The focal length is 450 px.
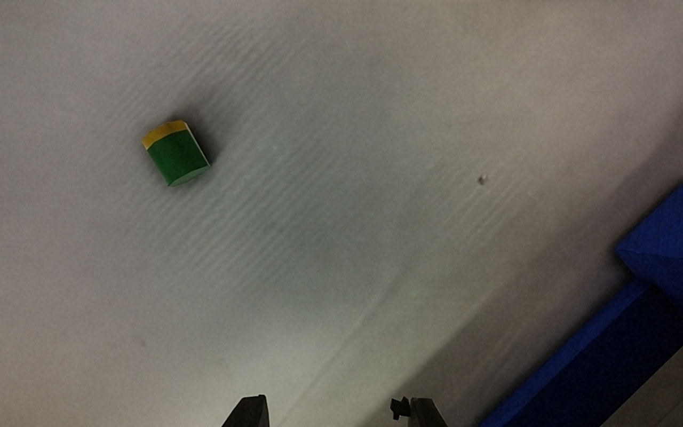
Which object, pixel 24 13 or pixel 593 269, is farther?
pixel 593 269

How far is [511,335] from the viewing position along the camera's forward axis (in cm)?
18.7

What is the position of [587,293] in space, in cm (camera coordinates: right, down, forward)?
(10.4, 3.4, 19.0)

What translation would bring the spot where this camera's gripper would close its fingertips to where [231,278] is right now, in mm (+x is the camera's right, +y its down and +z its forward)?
(-40, -19, 79)

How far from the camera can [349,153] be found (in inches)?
7.09

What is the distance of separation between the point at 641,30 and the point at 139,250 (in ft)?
0.738

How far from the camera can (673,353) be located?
0.593 ft

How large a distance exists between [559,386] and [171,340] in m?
0.153

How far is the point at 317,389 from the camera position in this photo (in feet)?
0.592

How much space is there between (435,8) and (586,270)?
0.126m

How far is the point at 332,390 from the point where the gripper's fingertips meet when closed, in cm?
8.7

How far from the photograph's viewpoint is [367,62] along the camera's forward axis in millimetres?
180

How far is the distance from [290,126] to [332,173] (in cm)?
2.5

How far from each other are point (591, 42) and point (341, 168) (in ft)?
0.387

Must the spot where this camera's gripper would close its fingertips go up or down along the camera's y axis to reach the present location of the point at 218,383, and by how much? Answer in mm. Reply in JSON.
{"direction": "down", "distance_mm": 22}

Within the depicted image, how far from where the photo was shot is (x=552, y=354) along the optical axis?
0.189 m

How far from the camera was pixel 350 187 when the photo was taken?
0.592 ft

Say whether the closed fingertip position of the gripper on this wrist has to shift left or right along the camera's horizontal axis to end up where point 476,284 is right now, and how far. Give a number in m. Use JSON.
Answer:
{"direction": "right", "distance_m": 0.058}

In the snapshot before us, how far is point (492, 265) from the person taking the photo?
186 mm

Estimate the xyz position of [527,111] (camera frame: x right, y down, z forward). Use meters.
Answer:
(0.077, -0.042, 0.186)

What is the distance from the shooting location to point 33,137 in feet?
0.555

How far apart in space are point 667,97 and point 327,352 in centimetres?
17.9

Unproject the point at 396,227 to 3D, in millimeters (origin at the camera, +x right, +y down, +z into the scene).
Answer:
(22, 6, 182)
